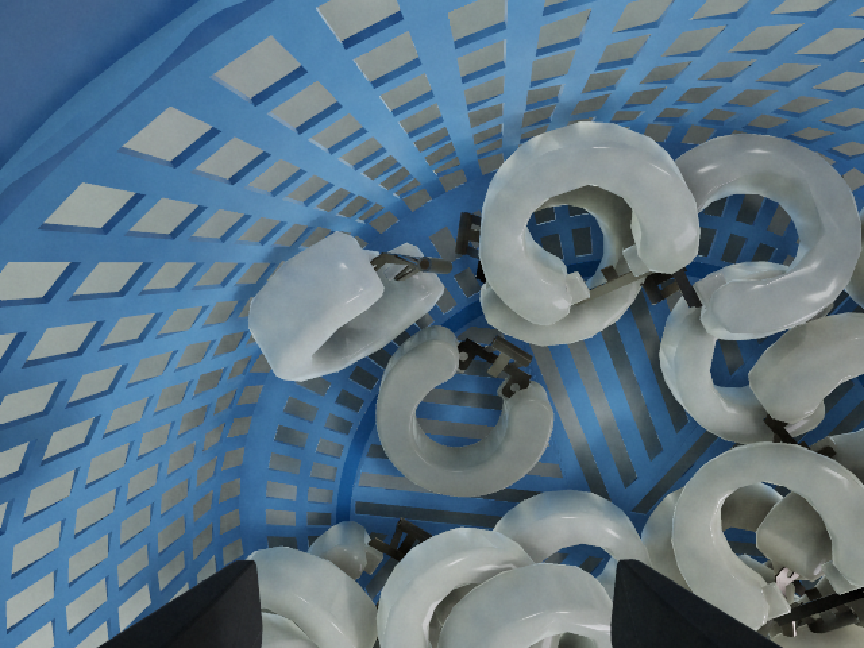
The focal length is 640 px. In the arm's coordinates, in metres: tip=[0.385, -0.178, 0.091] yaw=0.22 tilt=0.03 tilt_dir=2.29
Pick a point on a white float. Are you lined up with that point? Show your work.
White float: at (471, 477)
Where the gripper would land: (438, 408)
Offset right in the picture ≈ 0.009 m
Offset up in the picture ≈ -0.012 m
Picture right, in the arm's axes = (cos(yaw), sin(yaw)) = (cos(0.22), sin(0.22)) = (0.976, 0.218)
Picture up, in the arm's axes = (-sin(yaw), cos(yaw)) = (-0.218, 0.976)
Move = offset right × picture right + offset up × picture up = 0.009 × (0.976, 0.218) + (-0.012) × (-0.218, 0.976) = (0.011, -0.010) m
Goal = tip + move = (0.385, -0.178) + (0.011, -0.010) = (0.396, -0.188) m
Distance to move = √(0.011² + (-0.010)²) = 0.015 m
Lined up (within 0.02 m)? 0.015 < 0.02, so yes
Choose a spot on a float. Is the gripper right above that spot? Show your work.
Float: at (551, 290)
Where the gripper would land: (438, 408)
Offset right in the picture ≈ 0.023 m
Offset up in the picture ≈ 0.035 m
Picture right, in the arm's axes = (cos(yaw), sin(yaw)) = (cos(0.22), sin(0.22)) = (0.976, 0.218)
Picture up, in the arm's axes = (-sin(yaw), cos(yaw)) = (-0.218, 0.976)
Move = offset right × picture right + offset up × picture up = 0.023 × (0.976, 0.218) + 0.035 × (-0.218, 0.976) = (0.015, 0.039) m
Goal = tip + move = (0.385, -0.178) + (0.015, 0.039) = (0.400, -0.139) m
Distance to move = √(0.015² + 0.039²) = 0.042 m
Lined up (within 0.02 m)? 0.042 ≥ 0.02, so no
